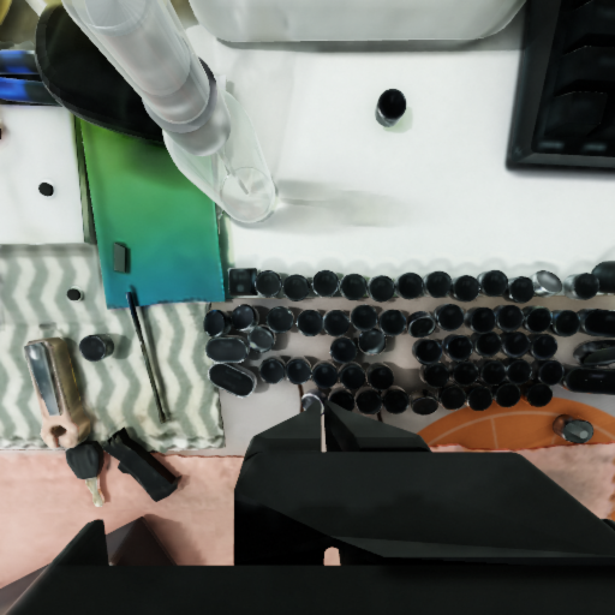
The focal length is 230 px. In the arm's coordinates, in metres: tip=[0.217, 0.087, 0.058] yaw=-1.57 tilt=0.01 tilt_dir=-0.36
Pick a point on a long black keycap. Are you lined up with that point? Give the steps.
Long black keycap: pixel (580, 382)
Spot straight below the gripper: (320, 403)
Offset right in the picture ≈ 0.163 m
Offset up in the picture ≈ 0.012 m
Picture right, in the arm's axes = (cos(yaw), sin(yaw)) = (cos(-1.57), sin(-1.57)) = (0.001, -1.000)
Picture up, in the arm's axes = (-sin(yaw), cos(yaw)) = (1.000, 0.001)
Move = offset right × picture right + offset up × picture up = 0.163 × (0.001, -1.000) + 0.012 × (1.000, 0.001) = (0.012, -0.163) m
Goal = tip + move = (0.217, 0.087) + (0.012, -0.163) = (0.229, -0.076) m
Length of the move = √(0.012² + (-0.163)²) = 0.163 m
Lined up (within 0.02 m)? 0.163 ≥ 0.02, so no
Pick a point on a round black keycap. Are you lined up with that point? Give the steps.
Round black keycap: pixel (216, 322)
Spot straight below the gripper: (320, 403)
Offset right in the picture ≈ -0.063 m
Offset up in the picture ≈ 0.051 m
Picture right, in the arm's axes = (cos(yaw), sin(yaw)) = (cos(-1.57), sin(-1.57)) = (0.001, -1.000)
Picture up, in the arm's axes = (-sin(yaw), cos(yaw)) = (1.000, 0.001)
Move = offset right × picture right + offset up × picture up = -0.063 × (0.001, -1.000) + 0.051 × (1.000, 0.001) = (0.051, 0.063) m
Goal = tip + move = (0.217, 0.087) + (0.051, 0.063) = (0.268, 0.150) m
Length of the move = √(0.051² + 0.063²) = 0.081 m
Lined up (within 0.02 m)? 0.081 ≥ 0.02, so no
